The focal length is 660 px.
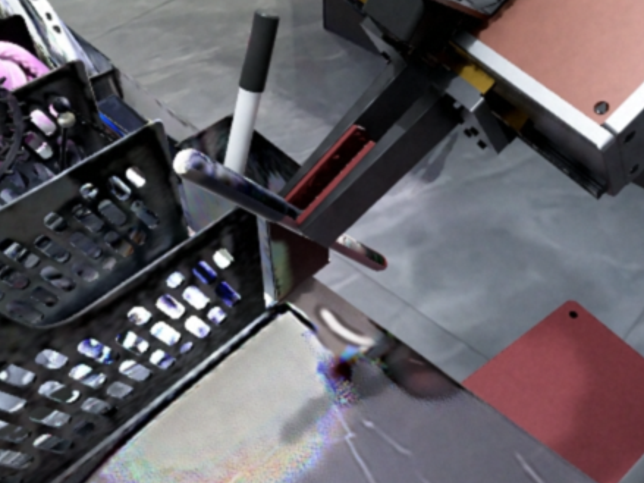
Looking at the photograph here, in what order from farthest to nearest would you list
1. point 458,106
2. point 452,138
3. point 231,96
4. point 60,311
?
point 231,96
point 452,138
point 60,311
point 458,106

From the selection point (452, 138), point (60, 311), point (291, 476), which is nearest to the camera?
point (291, 476)

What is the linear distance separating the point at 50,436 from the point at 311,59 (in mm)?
1639

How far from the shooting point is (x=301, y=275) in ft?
1.329

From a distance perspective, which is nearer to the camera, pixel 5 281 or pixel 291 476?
pixel 291 476

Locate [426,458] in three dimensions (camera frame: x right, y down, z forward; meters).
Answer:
(0.054, 0.112, 0.341)

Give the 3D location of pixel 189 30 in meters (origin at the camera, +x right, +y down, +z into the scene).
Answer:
(-0.385, -0.616, 1.947)

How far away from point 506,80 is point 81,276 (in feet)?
0.884

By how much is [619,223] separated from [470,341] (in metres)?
0.474

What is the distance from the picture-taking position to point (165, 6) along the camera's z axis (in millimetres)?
2029

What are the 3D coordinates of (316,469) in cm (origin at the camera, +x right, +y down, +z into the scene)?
(-0.3, 11.6, 33.8)

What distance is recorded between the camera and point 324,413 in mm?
358

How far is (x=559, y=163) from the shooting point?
0.233m

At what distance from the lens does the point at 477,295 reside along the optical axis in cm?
133.1

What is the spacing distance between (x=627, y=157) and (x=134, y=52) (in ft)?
6.066

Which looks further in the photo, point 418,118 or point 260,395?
point 260,395

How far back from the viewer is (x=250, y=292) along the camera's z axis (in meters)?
0.372

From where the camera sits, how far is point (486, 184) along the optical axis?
1.531m

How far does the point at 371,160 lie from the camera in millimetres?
247

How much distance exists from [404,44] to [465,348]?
43.01 inches

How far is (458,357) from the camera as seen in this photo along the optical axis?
1.242 meters

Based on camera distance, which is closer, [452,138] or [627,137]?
[627,137]

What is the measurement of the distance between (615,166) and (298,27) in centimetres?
184.7
